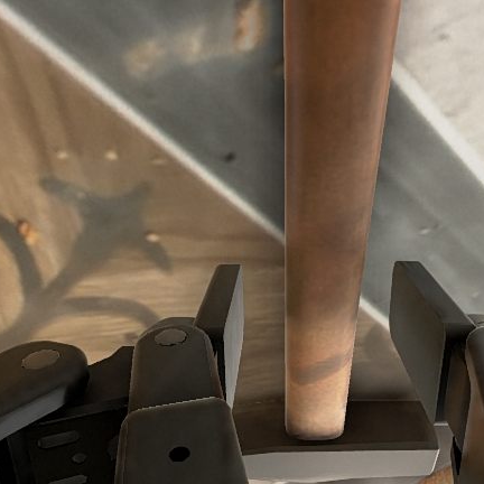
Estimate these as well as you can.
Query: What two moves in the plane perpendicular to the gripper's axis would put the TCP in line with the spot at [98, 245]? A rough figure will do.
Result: left 6 cm; up 1 cm
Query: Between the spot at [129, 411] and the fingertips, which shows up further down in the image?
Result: the spot at [129, 411]
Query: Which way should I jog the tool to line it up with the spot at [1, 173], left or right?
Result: left
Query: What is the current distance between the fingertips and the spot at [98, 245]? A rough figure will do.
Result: 6 cm
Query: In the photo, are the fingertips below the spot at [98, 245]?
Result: yes
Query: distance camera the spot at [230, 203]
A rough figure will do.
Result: 12 cm
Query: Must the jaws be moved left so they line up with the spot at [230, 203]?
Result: yes
